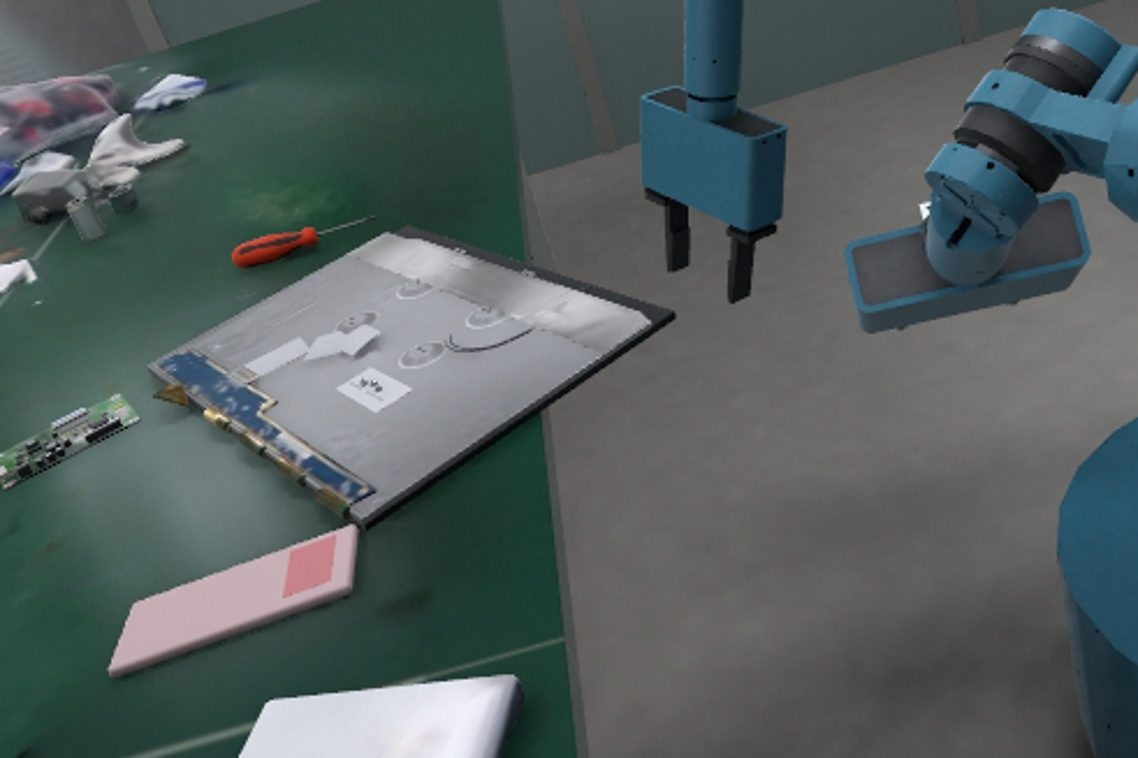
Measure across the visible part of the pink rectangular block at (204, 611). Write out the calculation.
Real size ≈ 15.2 cm
Endpoints: (118, 642), (356, 557)
Apparent size = √((356 − 118)² + (642 − 557)²) = 253 px
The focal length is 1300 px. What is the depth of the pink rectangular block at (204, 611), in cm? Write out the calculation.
Distance = focal length × real size / apparent size = 1300 × 15.2 / 253 = 78.1 cm
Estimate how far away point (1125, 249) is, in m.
2.345
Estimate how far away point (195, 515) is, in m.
0.915
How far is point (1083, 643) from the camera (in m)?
1.263
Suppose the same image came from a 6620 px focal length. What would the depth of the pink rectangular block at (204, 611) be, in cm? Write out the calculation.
Distance = focal length × real size / apparent size = 6620 × 15.2 / 253 = 397.7 cm
